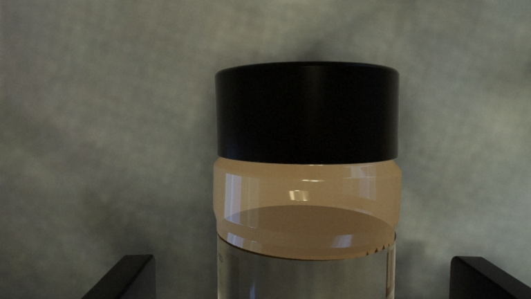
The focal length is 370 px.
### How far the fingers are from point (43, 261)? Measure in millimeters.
80 mm

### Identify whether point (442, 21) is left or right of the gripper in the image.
Right

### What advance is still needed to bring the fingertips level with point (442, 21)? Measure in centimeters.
1.8 cm

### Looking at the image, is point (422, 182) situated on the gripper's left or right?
Right

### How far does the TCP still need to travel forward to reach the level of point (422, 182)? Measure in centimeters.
1.7 cm

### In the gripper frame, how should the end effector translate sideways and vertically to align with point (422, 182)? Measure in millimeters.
39 mm to the right, then 23 mm up

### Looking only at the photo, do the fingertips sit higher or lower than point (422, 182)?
Lower

